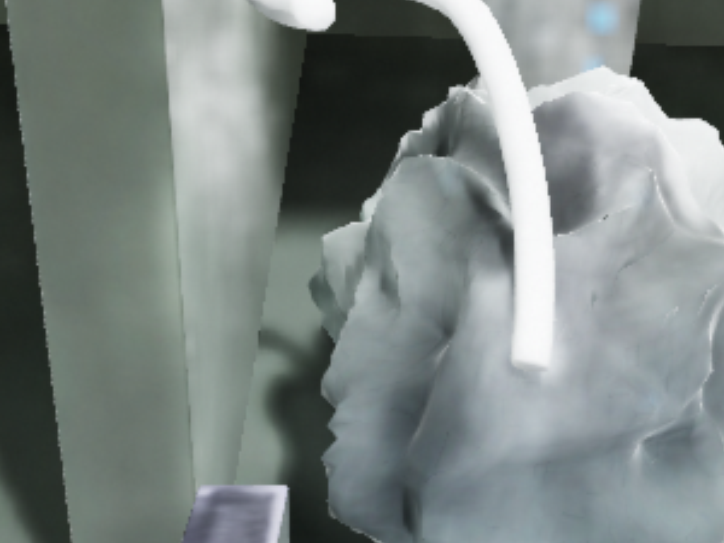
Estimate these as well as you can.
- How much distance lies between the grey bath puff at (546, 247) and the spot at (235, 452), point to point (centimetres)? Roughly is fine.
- Estimated: 10 cm.
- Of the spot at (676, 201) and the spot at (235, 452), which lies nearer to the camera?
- The spot at (676, 201) is closer.
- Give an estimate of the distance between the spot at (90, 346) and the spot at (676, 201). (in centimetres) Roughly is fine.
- approx 9 cm
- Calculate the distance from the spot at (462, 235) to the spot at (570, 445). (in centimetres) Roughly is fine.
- 3 cm or so.
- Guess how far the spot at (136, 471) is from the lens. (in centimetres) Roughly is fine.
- I'd say 27 cm.
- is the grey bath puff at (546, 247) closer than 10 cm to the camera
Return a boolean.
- false
